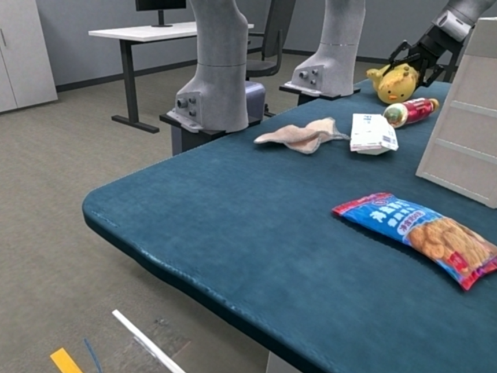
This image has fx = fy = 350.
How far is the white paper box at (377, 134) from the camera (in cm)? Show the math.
Physical span ≈ 9.2 cm
Edges: (351, 134), (395, 134)
Apparent span = 395 − 351 = 44 px
Distance = focal length × physical span / apparent span = 350 × 9.2 / 44 = 73.2 cm
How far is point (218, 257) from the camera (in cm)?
44.6
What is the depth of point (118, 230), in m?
0.50
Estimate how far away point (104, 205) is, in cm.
55.7
